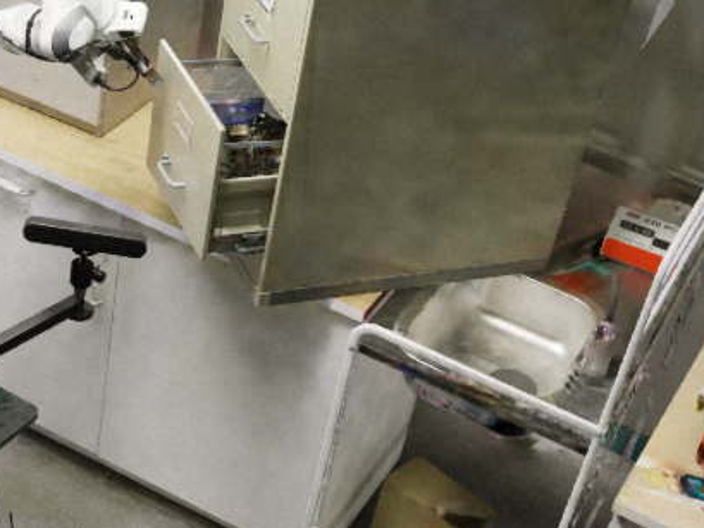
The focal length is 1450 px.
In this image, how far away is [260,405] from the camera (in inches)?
131.10

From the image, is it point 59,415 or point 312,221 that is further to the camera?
point 59,415

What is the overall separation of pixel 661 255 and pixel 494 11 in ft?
2.813

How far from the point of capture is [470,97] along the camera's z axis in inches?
113.46

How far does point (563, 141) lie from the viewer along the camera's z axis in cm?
306.8

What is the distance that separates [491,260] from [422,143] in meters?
0.410

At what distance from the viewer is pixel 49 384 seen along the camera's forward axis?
362.9 centimetres

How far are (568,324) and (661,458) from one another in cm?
50.8

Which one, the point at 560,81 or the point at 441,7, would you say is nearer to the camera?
the point at 441,7

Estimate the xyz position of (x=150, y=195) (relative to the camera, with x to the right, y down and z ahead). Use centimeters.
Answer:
(-45.0, -15.4, 324.8)

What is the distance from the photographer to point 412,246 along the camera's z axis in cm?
306.6

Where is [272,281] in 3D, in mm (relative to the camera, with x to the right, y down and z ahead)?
(-161, 35, 2957)

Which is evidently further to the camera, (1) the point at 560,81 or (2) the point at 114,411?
(2) the point at 114,411

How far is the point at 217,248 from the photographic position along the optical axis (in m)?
2.881

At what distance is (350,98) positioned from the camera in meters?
2.756

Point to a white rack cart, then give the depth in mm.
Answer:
(570, 389), 2963 mm

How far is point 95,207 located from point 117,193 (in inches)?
3.04

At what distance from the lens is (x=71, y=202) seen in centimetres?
329.8
